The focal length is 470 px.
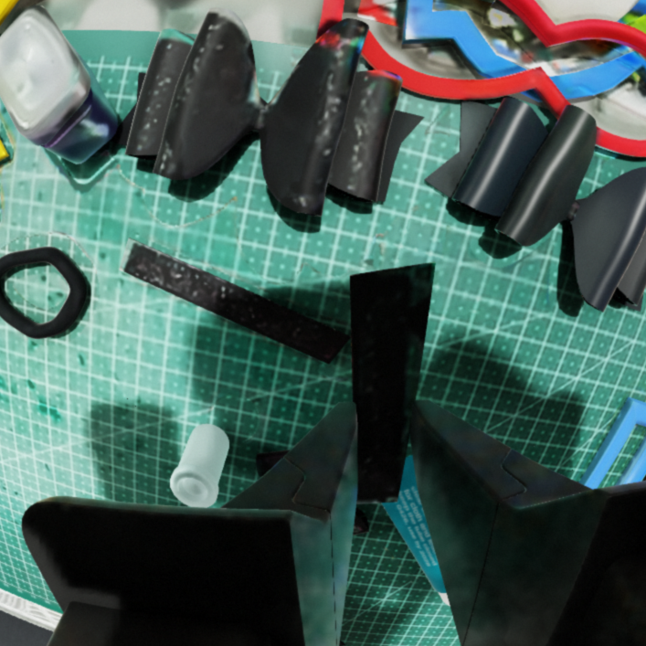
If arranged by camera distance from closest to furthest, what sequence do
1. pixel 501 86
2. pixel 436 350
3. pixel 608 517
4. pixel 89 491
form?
1. pixel 608 517
2. pixel 501 86
3. pixel 436 350
4. pixel 89 491

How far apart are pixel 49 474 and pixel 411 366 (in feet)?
0.565

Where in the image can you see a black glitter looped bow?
[317,149]

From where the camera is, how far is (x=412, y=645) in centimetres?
21.3

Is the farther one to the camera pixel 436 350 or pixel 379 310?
pixel 436 350

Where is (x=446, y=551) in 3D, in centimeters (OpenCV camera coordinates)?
(2.3, 4.3, 7.9)

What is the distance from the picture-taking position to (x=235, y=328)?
158 millimetres

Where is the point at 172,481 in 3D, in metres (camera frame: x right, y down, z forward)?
(-0.050, 0.051, 0.143)

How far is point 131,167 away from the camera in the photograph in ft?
0.462

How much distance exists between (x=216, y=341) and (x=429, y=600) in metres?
0.163

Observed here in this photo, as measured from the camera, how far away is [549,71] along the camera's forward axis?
0.130 metres

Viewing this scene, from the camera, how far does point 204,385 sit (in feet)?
0.539

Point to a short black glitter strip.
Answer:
(387, 364)

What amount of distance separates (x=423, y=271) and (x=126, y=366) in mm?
117

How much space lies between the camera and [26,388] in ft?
0.547

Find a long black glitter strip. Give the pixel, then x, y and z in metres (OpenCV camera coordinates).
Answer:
[185,281], at (-0.045, -0.014, 0.150)

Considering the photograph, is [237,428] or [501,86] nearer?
[501,86]

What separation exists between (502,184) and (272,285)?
0.259ft

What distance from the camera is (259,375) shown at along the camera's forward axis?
16.3 cm

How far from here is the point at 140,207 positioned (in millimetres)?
145
